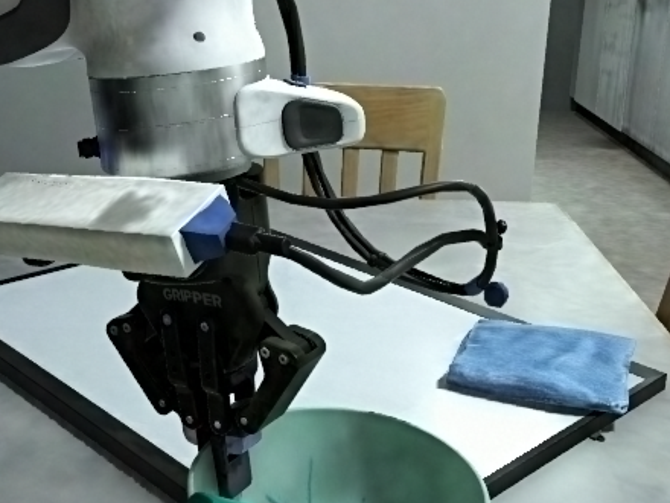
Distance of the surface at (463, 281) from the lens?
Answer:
1130 mm.
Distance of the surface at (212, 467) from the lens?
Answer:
520 mm.
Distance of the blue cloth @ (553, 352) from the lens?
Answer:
872 mm.
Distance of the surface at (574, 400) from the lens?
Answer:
808 mm.
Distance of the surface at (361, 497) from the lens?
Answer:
563 mm.
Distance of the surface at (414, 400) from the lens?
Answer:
825 mm.
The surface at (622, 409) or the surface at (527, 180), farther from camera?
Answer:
The surface at (527, 180).
